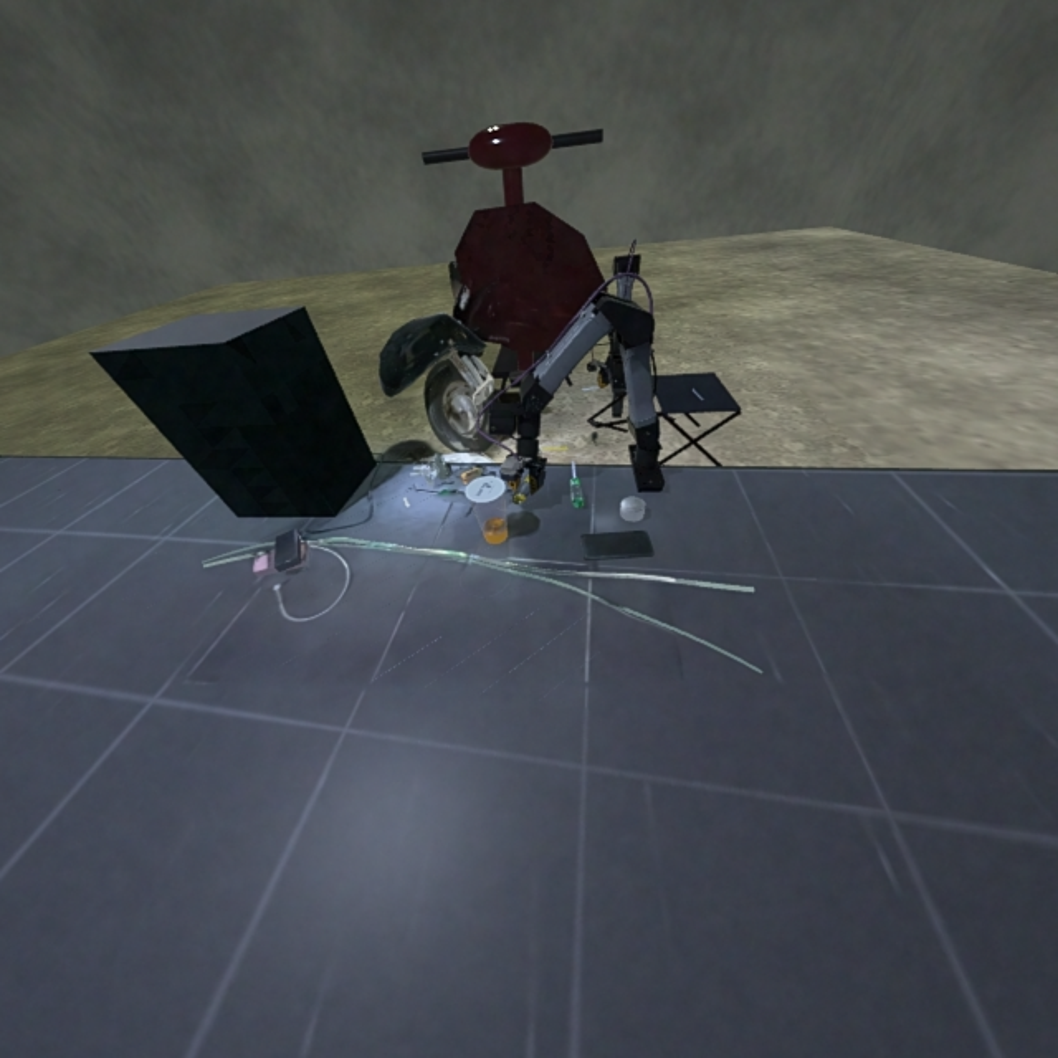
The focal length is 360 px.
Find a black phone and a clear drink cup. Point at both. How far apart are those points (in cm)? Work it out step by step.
Black phone: at (630, 544), depth ~ 81.1 cm
Clear drink cup: at (485, 506), depth ~ 76.7 cm
Gap in the image plane ~ 33.7 cm
Depth gap = 81.1 - 76.7 = 4.4 cm
Straight-line distance = sqrt(gap in the image plane**2 + depth gap**2) = sqrt(33.7**2 + 4.4**2) = 34.0 cm
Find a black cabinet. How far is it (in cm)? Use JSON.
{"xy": [295, 462], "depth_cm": 85.8}
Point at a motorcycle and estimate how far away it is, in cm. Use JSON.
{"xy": [518, 258], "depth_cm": 128.2}
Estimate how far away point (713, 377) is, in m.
1.25
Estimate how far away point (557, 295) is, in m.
1.35
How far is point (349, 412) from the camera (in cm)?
101.6
